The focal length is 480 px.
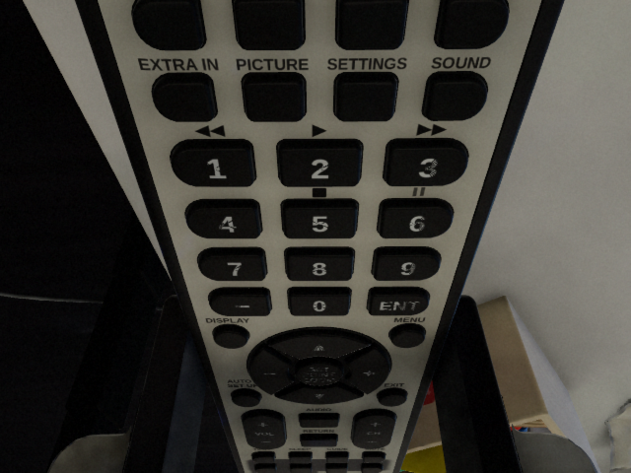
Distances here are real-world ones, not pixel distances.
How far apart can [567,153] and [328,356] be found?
139 millimetres

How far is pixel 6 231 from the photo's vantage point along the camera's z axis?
1.241 metres

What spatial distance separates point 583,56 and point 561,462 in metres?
0.132

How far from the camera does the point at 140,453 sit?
74 millimetres

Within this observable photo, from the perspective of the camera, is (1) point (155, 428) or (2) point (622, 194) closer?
(1) point (155, 428)

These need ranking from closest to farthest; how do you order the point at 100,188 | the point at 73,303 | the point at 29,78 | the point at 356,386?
the point at 356,386
the point at 29,78
the point at 100,188
the point at 73,303

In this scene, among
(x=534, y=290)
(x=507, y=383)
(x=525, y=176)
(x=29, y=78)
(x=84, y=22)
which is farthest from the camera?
(x=29, y=78)

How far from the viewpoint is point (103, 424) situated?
0.601 metres

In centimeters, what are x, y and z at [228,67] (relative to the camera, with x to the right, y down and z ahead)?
(-1.0, -1.9, 5.3)

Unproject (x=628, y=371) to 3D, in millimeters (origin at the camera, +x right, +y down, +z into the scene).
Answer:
(199, 85, 304)

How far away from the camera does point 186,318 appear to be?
8.8 centimetres

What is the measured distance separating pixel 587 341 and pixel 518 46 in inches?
10.88

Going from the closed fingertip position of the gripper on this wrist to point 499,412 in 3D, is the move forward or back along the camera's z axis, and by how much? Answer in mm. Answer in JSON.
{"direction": "back", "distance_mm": 28}

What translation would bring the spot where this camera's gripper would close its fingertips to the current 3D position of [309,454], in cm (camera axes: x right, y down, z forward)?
(-0.3, 4.4, 2.6)

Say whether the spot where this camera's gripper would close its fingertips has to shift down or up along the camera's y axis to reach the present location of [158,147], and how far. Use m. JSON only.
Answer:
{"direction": "up", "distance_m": 0.028}

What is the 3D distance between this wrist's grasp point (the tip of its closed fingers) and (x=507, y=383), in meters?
0.149

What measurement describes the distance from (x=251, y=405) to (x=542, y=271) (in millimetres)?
176

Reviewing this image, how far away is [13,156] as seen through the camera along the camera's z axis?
1.076 meters

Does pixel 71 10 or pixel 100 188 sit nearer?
pixel 71 10

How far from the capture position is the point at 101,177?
1125 millimetres

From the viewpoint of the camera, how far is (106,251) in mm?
1305

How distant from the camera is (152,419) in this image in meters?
0.078

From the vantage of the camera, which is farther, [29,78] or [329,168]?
[29,78]

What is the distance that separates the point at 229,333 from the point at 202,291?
0.011 meters

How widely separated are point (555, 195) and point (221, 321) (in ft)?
0.533

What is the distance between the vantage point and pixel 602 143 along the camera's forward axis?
0.179m

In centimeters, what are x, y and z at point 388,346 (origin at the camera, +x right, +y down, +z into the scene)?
(1.4, 2.2, 9.4)
